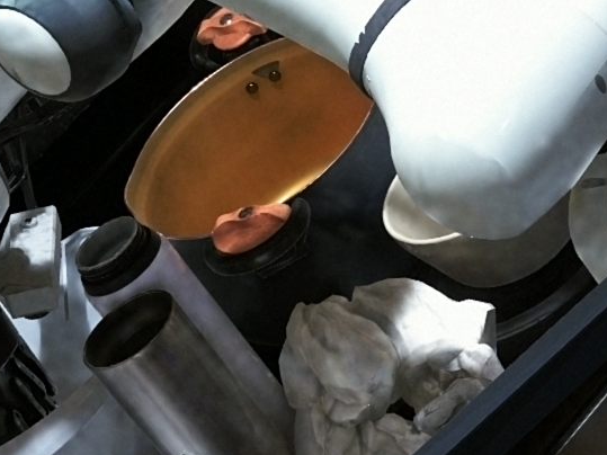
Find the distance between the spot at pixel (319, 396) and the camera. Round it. It's about 2.5 meters away.
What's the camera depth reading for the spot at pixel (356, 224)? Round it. It's roughly 2.6 meters from the lens.
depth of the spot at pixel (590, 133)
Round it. Around 2.0 meters.
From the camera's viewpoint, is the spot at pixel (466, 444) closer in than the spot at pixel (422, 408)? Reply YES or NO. YES.
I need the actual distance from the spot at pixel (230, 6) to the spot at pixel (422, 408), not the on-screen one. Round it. I get 0.4 meters.
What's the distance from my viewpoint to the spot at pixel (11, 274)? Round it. It's about 2.6 meters away.
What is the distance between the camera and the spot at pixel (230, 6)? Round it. That's 2.1 meters.
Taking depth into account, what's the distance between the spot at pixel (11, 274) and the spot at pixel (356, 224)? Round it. Estimated: 0.3 meters.
